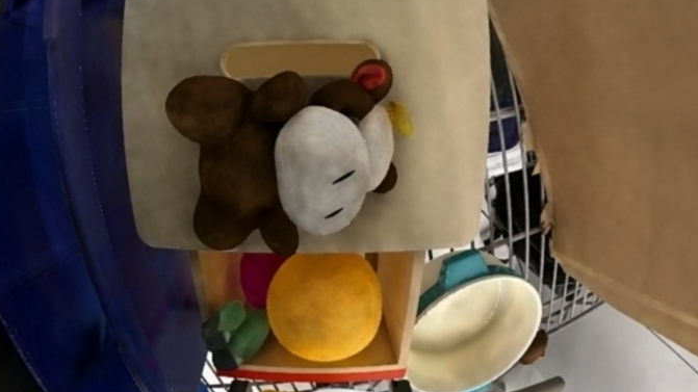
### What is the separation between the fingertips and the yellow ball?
The gap is 46 millimeters.

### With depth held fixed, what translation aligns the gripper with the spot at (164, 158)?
The move is 63 millimeters to the left and 96 millimeters up.

